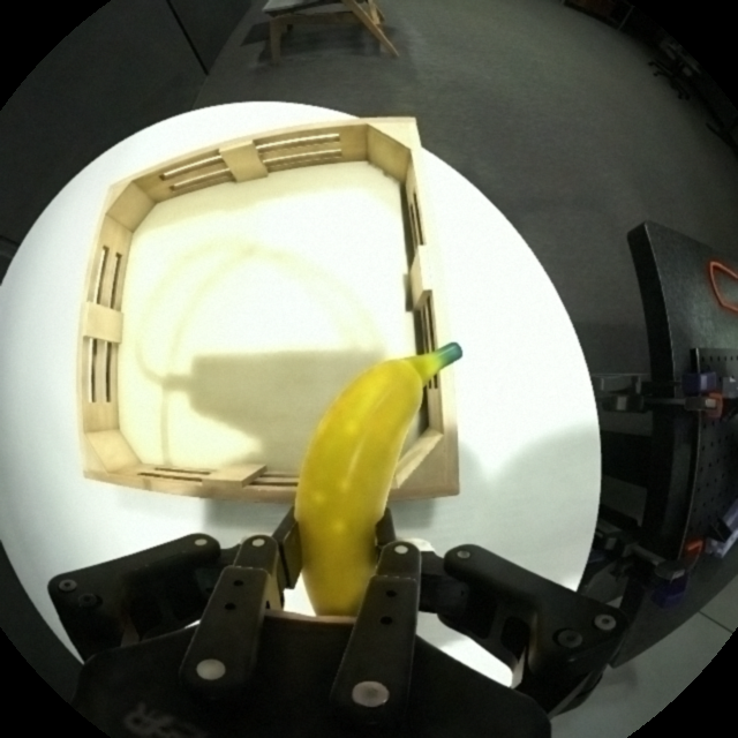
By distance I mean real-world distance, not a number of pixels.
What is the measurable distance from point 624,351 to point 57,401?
5.236 ft

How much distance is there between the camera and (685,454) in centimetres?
20.8

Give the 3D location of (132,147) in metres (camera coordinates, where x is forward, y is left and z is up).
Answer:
(0.260, 0.328, 0.307)

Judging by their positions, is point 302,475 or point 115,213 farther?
point 115,213

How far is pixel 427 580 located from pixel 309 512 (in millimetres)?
49

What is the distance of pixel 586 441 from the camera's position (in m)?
0.222

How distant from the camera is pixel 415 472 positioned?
0.171m

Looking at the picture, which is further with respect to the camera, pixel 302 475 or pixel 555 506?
pixel 555 506

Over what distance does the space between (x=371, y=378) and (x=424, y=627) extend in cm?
25.8

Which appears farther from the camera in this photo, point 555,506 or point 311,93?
point 311,93

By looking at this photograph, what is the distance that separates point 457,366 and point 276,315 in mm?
144

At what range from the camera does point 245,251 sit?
9.22 inches

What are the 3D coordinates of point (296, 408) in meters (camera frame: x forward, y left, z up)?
(0.224, 0.053, -0.029)

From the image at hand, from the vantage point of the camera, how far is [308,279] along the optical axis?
9.09 inches

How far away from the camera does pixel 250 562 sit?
0.234ft

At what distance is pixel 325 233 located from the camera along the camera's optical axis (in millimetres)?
234

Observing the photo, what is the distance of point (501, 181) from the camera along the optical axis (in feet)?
3.372
